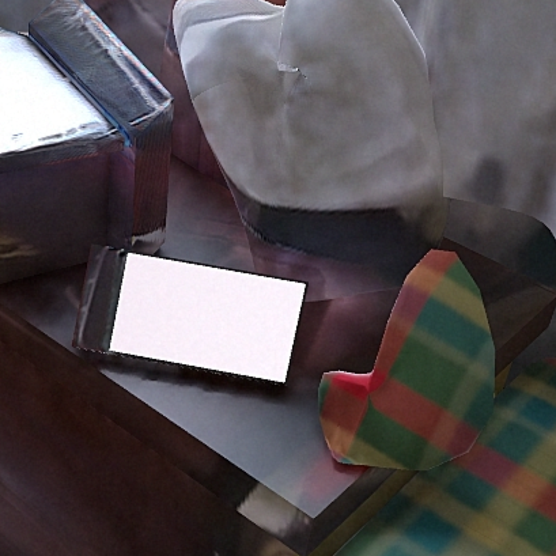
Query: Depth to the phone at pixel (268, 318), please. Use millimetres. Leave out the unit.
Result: 647
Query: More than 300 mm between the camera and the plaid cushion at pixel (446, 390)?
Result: yes
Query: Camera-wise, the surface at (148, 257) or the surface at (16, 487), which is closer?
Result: surface at (148, 257)
